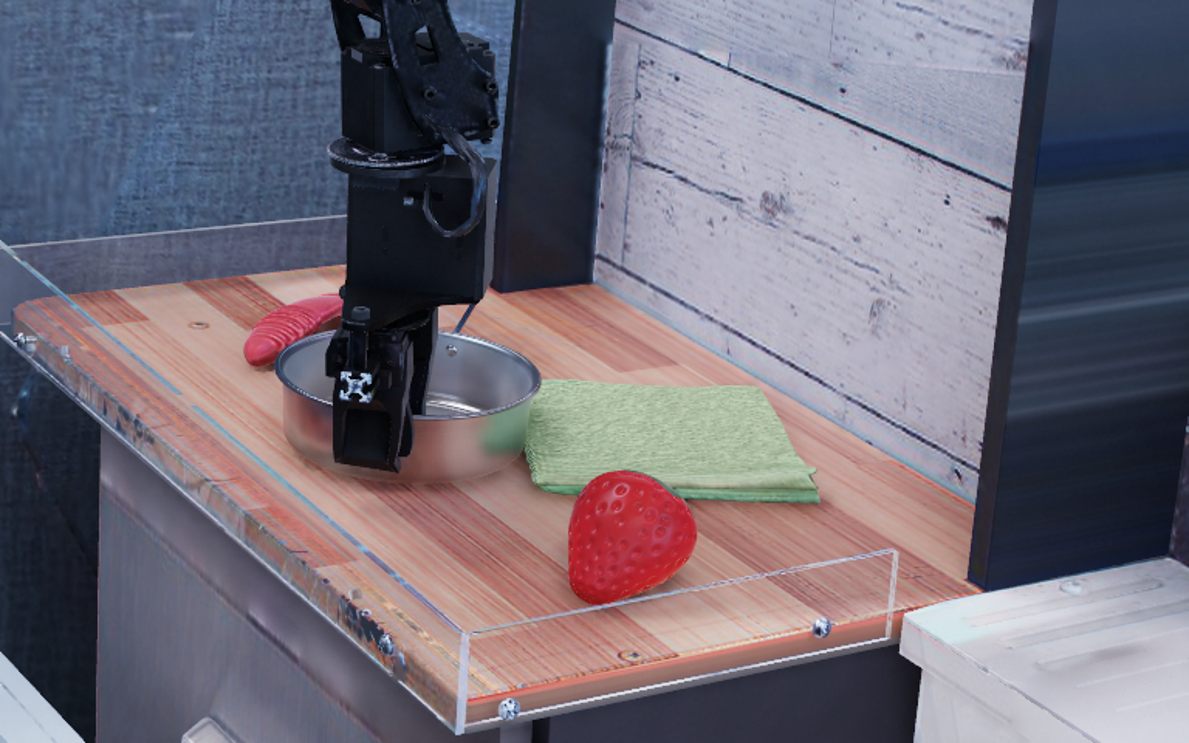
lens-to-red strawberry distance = 0.906 meters
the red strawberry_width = 0.042 meters
